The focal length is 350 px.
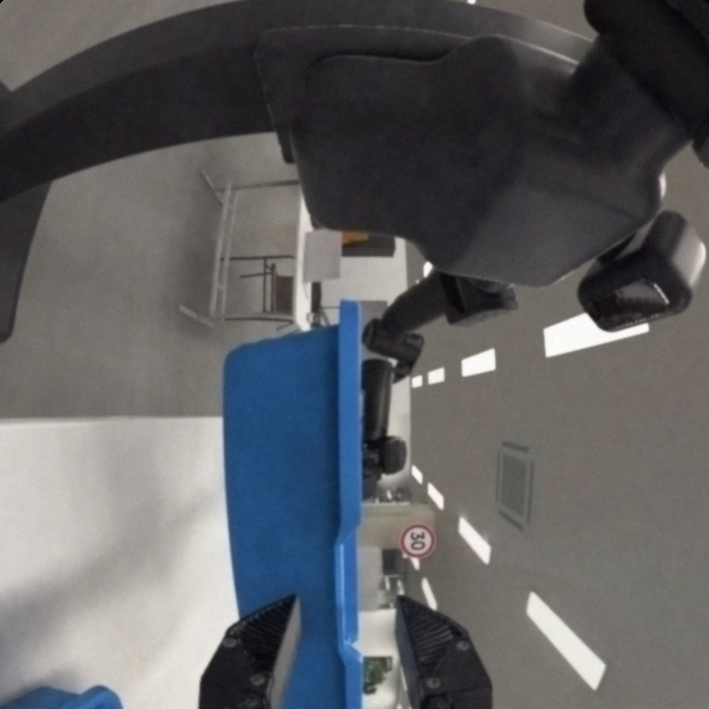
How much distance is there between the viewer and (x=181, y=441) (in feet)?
1.698

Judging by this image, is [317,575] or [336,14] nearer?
[317,575]

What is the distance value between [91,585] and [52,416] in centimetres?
98.9

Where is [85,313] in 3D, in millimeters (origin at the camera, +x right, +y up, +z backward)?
(-1044, 170, -1077)

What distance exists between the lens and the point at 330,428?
0.170 m

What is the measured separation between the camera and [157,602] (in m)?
0.358

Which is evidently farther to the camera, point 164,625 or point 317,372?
point 164,625

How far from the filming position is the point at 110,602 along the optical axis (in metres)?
0.261

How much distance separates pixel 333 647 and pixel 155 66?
542mm

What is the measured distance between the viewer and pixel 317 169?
25.5cm

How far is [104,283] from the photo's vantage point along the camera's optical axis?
46.64 inches

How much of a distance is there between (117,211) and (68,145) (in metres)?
1.144

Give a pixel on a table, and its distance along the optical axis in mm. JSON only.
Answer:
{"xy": [299, 306], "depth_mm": 1922}

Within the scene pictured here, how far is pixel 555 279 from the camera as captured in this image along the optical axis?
35.5cm

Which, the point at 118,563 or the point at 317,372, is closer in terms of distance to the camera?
the point at 317,372

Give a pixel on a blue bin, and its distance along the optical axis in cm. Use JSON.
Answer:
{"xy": [320, 514], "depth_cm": 16.5}

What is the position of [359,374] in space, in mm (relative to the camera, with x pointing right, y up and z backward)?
(2, -9, -163)

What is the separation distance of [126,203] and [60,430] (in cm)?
149.2

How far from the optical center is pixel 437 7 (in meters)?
0.264
